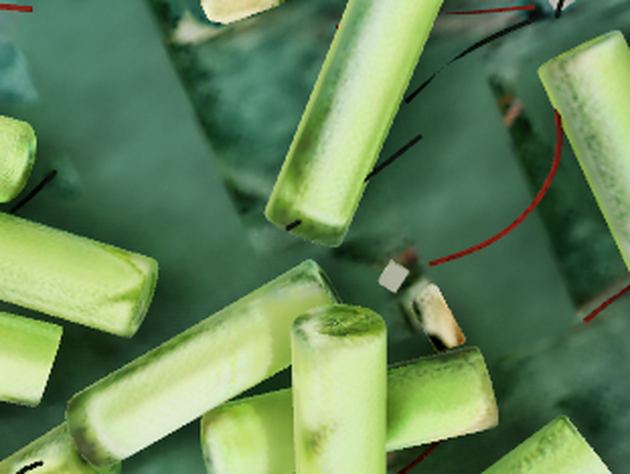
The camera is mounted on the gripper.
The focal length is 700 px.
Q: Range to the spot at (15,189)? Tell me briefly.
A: Around 12.7 cm.
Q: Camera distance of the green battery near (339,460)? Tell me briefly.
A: Approximately 10.8 cm.
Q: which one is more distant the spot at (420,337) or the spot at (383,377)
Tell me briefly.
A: The spot at (420,337), by depth.
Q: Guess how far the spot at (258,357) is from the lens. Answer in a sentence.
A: I'd say 12.2 cm.
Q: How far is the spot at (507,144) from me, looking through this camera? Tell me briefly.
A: Somewhere near 12.9 cm.
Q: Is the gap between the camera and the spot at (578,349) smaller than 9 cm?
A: no
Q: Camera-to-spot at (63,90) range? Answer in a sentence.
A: I'd estimate 13.1 cm.
